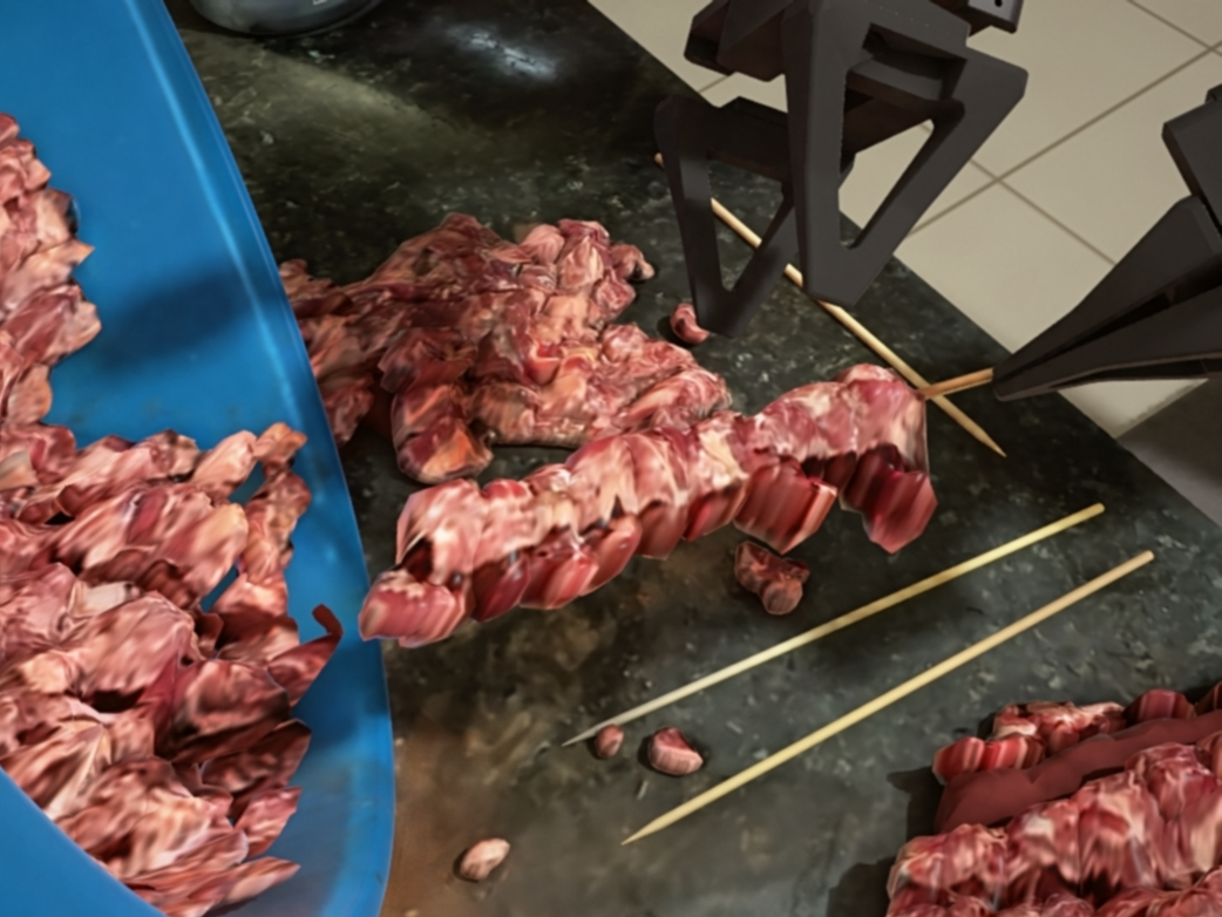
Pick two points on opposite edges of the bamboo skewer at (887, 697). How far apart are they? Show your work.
Physical size ≈ 24.4 cm
Edges: (621, 844), (1151, 553)
Size in the image = √((1151 − 621)² + (844 − 553)²) = 605 px
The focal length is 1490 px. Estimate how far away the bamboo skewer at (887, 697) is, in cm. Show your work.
Depth = focal length × physical size / size in the image = 1490 × 24.4 / 605 = 60.1 cm
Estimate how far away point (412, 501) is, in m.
0.425
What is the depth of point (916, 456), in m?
0.460
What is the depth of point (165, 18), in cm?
62.3
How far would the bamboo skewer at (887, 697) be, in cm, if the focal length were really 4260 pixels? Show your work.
Depth = focal length × physical size / size in the image = 4260 × 24.4 / 605 = 171.8 cm
